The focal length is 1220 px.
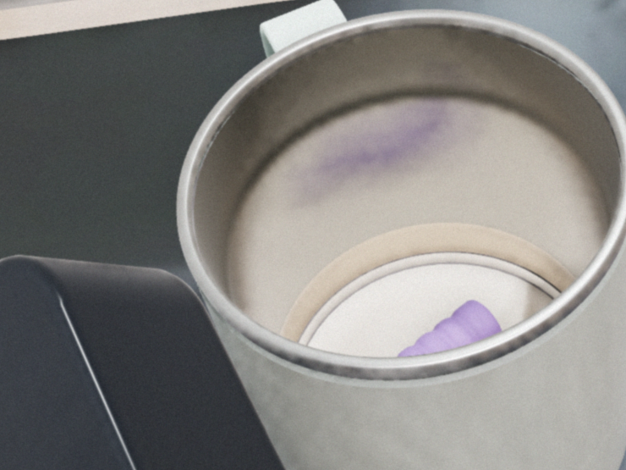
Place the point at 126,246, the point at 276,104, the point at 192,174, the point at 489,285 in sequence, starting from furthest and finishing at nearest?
the point at 126,246, the point at 489,285, the point at 276,104, the point at 192,174

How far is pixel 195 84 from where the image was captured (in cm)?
39.0

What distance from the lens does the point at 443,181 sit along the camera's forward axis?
291mm

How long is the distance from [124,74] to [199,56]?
0.025 m

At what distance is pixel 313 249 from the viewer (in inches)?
11.62

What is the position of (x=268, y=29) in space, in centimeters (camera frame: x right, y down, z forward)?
(-1.0, -4.6, 27.7)

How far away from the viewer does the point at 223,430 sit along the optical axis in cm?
16.6

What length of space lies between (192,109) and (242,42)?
31 mm

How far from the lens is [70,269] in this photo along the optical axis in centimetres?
17.0

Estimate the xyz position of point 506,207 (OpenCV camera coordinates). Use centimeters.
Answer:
(4.6, -0.7, 29.1)

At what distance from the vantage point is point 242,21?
0.403 m

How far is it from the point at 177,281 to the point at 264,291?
0.096 metres

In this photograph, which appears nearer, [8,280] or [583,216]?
[8,280]

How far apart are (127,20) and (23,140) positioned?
58mm

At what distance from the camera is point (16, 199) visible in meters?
0.374

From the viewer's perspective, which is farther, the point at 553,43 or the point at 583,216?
the point at 583,216

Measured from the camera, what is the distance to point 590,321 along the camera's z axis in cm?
21.6

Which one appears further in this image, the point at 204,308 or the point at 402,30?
the point at 402,30

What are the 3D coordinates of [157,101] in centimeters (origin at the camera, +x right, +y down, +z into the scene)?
(-4.9, -4.2, 38.8)

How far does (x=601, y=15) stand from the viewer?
37.5 centimetres

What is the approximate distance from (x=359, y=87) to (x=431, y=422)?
8.2 centimetres

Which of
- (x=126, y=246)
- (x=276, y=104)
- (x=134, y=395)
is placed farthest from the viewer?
(x=126, y=246)
